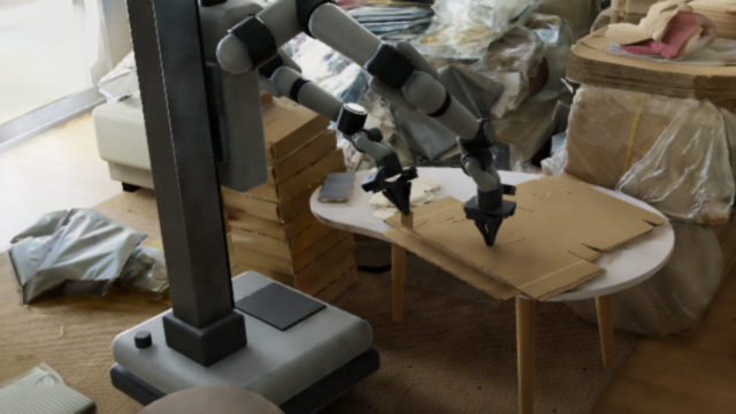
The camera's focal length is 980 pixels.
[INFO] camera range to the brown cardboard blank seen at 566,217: 2.30m.
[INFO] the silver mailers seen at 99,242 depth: 3.07m.
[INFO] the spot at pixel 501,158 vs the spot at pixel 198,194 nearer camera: The spot at pixel 198,194.
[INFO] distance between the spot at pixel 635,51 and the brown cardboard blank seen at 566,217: 0.52m.
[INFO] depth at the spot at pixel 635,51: 2.51m.
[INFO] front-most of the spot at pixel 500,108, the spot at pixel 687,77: The spot at pixel 687,77.
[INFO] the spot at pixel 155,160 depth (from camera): 2.11m.
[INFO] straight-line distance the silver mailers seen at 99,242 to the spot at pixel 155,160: 1.06m.
